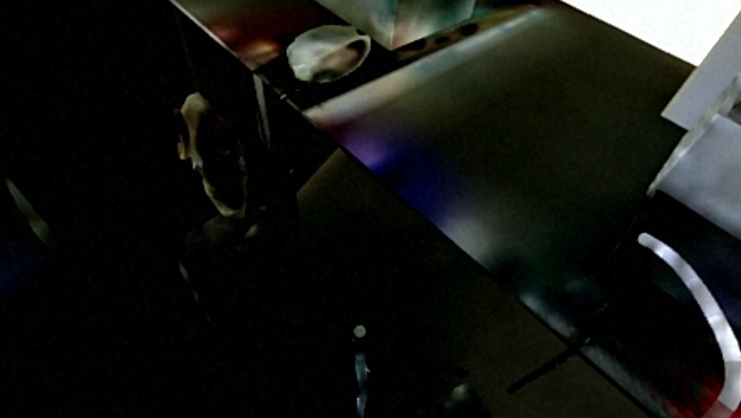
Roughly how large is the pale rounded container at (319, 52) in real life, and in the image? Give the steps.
Physical span ~ 12.4 cm
Edge pixels: (286, 53), (368, 53)
Span in the image = 368 - 286 = 82 px
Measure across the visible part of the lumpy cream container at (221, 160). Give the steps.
Physical span ~ 22.6 cm
Edge pixels: (182, 106), (247, 196)
Span in the image = sqrt((247 - 182)**2 + (196 - 106)**2) = 111 px
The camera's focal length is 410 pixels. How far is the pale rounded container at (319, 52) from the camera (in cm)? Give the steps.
Distance from the camera = focal length * physical span / span in the image = 410 * 12.4 / 82 = 62.0 cm
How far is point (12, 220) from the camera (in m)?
0.397
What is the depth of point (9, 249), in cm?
38.7
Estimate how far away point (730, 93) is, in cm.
50.7
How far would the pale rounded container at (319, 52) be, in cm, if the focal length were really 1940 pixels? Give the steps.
Distance from the camera = focal length * physical span / span in the image = 1940 * 12.4 / 82 = 293.4 cm
